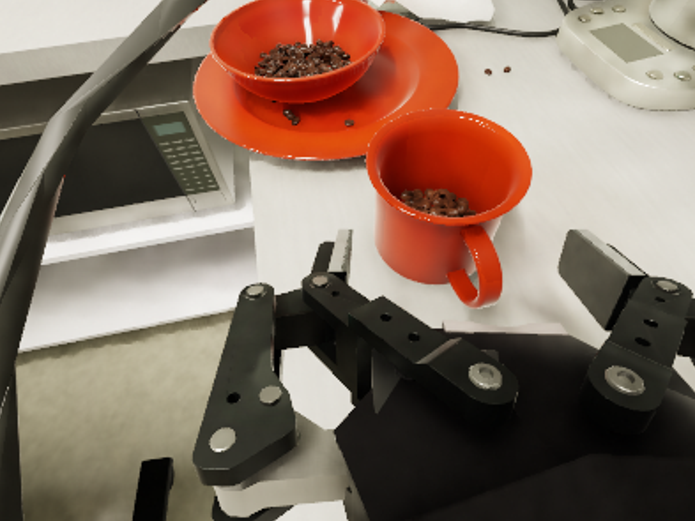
How far back from the lens is point (679, 219)? (in cm)
27.3

What's the distance from my viewpoint to the red bowl at (333, 27)? (in cm)
38.0

What's the camera's distance to the red mug at (418, 230)? (in cm)
20.6

farther from camera: point (446, 182) than point (347, 421)?
Yes.

Estimate how far the red bowl at (333, 27) lies from the red mug at (418, 230) in the physical scene. (in cm)
28.9

From the camera, how far is point (375, 347)? (in cm)
9.1

Tell me how far into the scene point (285, 500) sits, measured from the camera. (in cm)
7.8

Can you estimate how far point (285, 500) is from point (375, 347)? (in cm)
3.6

